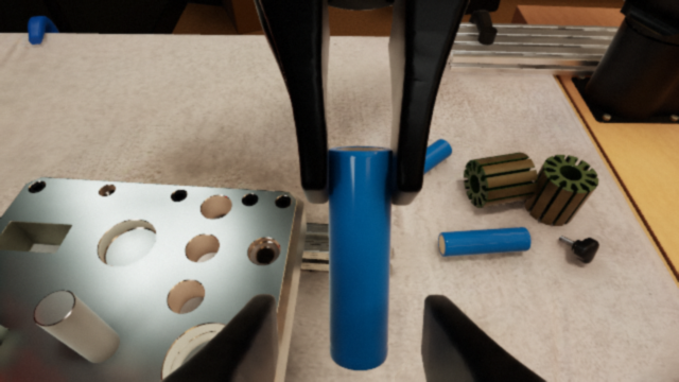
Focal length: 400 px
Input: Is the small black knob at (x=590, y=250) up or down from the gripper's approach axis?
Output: Down.
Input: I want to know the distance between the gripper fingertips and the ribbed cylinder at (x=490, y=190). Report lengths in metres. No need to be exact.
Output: 0.23 m.
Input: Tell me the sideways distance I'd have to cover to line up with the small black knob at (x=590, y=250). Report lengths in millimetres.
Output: Right 178 mm.
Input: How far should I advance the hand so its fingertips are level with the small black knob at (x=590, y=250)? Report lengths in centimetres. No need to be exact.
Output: 17 cm.
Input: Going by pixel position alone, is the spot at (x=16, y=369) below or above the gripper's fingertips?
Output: Below.
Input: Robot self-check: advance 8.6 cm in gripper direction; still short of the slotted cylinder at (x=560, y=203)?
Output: Yes.
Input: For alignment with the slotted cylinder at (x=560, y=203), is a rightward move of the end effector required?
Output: Yes.
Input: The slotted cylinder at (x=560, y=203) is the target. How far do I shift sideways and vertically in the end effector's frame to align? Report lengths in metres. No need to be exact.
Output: Right 0.16 m, then down 0.03 m.
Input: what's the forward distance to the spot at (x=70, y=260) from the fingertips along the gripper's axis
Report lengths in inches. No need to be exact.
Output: 4 in.
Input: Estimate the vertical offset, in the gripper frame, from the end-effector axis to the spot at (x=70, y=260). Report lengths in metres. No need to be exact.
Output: Down 0.04 m.
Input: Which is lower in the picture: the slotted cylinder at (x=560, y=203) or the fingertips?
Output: The fingertips.
